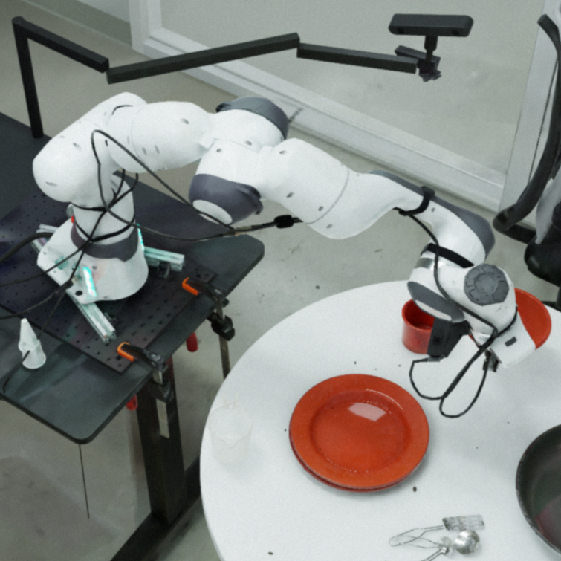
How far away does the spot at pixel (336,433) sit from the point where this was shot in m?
2.29 m or so.

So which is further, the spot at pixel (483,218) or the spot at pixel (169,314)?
The spot at pixel (169,314) sits farther back.

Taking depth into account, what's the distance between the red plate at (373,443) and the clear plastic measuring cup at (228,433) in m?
roughly 0.27 m

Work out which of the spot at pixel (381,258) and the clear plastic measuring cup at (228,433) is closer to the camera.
I'd say the clear plastic measuring cup at (228,433).

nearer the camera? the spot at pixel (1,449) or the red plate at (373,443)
Looks like the red plate at (373,443).

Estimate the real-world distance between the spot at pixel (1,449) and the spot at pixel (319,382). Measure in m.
I'd say 1.12 m.

